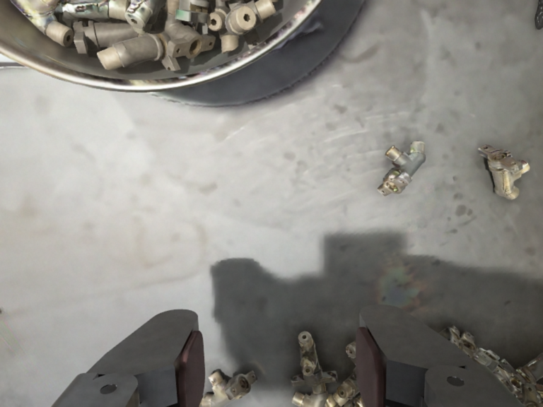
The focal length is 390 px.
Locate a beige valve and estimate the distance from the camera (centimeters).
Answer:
(251, 11), 18.7 centimeters

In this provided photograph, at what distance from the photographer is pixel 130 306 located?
293 mm

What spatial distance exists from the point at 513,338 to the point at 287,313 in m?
0.192

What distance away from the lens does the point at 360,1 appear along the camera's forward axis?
27.1cm

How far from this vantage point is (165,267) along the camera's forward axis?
291mm

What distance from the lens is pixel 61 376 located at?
29.8 cm

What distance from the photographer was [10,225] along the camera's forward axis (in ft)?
0.907

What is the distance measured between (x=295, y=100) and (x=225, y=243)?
0.116m

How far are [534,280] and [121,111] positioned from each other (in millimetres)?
345

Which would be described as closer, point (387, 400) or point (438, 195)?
point (387, 400)

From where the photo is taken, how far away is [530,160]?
30.0cm

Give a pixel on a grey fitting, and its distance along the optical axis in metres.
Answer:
(417, 155), 0.277 metres

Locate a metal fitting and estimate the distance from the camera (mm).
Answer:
(306, 343), 294 mm

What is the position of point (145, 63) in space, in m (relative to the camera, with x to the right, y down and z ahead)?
(-0.079, -0.088, 0.246)

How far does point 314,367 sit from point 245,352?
0.180 feet

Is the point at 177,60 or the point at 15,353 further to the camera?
the point at 15,353

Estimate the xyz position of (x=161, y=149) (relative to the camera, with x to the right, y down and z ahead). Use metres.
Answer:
(-0.078, -0.038, 0.276)

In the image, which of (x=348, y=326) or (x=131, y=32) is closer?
(x=131, y=32)

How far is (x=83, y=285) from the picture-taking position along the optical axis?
288mm

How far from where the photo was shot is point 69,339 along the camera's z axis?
0.964 feet

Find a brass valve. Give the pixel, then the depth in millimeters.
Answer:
[229,394], 275 millimeters
